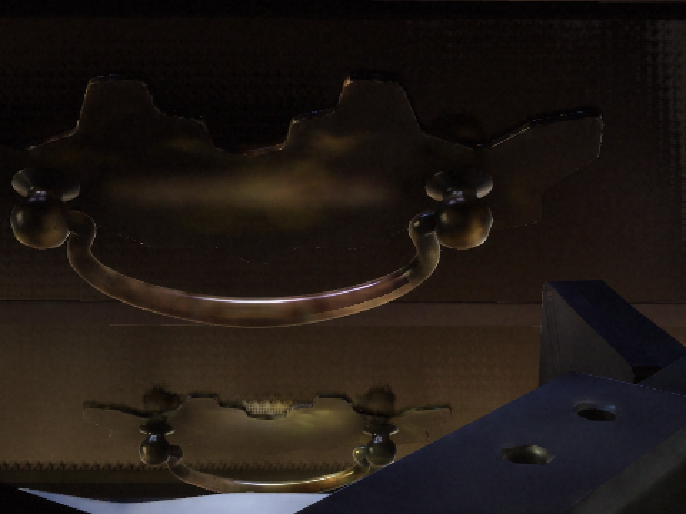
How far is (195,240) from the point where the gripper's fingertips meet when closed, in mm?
32

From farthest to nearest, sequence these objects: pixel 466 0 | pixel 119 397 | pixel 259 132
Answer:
pixel 119 397
pixel 259 132
pixel 466 0

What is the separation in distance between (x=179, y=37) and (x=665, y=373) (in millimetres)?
72

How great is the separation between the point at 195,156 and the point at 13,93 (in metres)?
0.03

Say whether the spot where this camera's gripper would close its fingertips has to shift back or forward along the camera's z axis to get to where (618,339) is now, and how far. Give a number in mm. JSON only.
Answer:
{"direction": "back", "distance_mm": 40}

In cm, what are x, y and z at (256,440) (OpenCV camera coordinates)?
(-2.5, 5.3, 30.5)

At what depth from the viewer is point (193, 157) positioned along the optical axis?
6.01 inches

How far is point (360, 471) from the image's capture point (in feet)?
0.99

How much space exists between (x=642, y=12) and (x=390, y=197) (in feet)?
0.17

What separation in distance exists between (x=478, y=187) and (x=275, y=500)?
97 mm

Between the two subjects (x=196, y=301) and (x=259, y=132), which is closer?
(x=259, y=132)

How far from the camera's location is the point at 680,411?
68 millimetres

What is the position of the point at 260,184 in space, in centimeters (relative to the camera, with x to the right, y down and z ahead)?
(-1.2, -1.1, 16.0)

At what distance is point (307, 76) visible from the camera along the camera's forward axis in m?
0.14

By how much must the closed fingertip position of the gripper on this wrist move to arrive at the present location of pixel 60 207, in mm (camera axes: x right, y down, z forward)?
(-24, -17, 6)

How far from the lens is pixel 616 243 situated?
0.18m

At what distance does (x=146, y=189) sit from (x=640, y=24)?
0.07 m

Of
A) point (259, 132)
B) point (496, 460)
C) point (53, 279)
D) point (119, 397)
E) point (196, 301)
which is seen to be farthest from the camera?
point (119, 397)

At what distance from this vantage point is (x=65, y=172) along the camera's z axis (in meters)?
0.16

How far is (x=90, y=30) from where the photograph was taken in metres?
0.13

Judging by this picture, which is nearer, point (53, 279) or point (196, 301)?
point (196, 301)

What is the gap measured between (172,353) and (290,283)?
0.200 ft

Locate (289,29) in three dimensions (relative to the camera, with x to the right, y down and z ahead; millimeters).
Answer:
(-6, -28, 129)

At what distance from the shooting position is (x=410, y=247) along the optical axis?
182 millimetres

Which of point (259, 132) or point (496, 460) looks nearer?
point (496, 460)

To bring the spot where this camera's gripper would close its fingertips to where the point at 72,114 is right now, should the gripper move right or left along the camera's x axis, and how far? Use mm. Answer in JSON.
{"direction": "left", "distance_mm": 19}

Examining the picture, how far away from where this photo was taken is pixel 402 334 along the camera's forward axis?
236 millimetres
